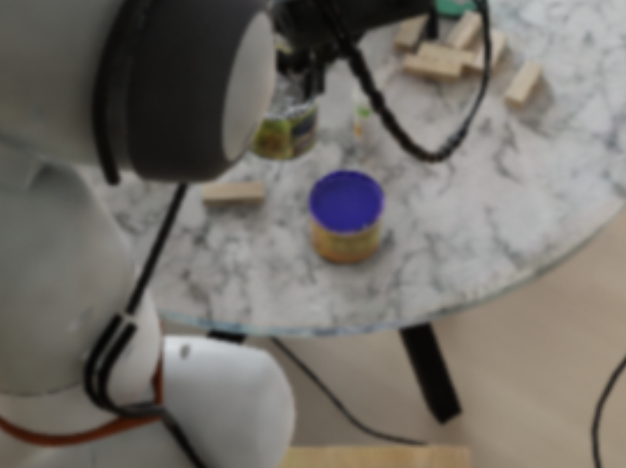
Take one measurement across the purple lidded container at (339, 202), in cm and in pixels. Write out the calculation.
Real size ≈ 8.6 cm
Opposite edges: (308, 202), (384, 202)
Apparent size = 384 − 308 = 76 px
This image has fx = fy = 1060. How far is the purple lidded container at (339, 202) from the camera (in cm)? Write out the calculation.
Distance from the camera = focal length × real size / apparent size = 1060 × 8.6 / 76 = 119.9 cm
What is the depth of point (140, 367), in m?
0.596
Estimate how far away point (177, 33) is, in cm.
43.5
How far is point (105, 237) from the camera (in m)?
0.510
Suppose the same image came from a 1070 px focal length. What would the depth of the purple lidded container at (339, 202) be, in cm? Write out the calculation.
Distance from the camera = focal length × real size / apparent size = 1070 × 8.6 / 76 = 121.1 cm
